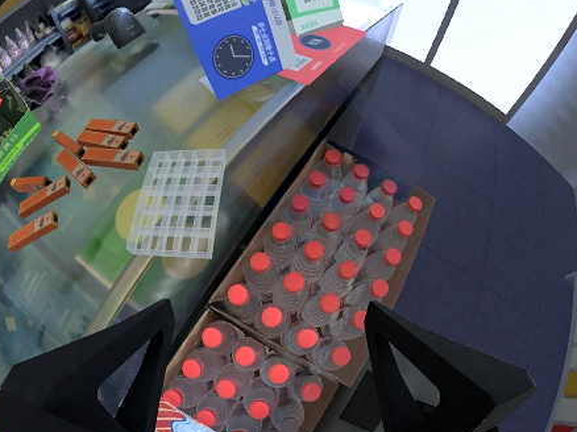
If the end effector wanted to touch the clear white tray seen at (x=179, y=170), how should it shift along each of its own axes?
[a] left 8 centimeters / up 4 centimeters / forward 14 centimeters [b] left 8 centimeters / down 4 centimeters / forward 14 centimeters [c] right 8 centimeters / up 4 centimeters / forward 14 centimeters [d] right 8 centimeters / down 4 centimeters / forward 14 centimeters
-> a
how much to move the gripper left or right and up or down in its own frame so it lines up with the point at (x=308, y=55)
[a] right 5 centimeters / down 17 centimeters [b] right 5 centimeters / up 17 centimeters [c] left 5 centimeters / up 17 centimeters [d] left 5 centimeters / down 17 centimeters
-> b
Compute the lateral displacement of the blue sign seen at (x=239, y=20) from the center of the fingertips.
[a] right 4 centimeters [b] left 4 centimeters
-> b
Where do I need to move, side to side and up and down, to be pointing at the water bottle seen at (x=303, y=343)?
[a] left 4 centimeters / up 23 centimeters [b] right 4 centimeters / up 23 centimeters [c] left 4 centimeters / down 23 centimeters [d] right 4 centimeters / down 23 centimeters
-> d
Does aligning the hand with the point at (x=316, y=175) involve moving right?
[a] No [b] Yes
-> b
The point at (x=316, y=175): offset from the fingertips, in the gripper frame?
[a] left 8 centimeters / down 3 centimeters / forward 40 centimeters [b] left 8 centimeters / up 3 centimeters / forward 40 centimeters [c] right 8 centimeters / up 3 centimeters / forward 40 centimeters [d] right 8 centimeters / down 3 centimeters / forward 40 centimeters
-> d
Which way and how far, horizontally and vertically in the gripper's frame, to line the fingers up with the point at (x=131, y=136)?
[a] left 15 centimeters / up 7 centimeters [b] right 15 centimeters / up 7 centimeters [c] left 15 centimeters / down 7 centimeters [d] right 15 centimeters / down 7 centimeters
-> a
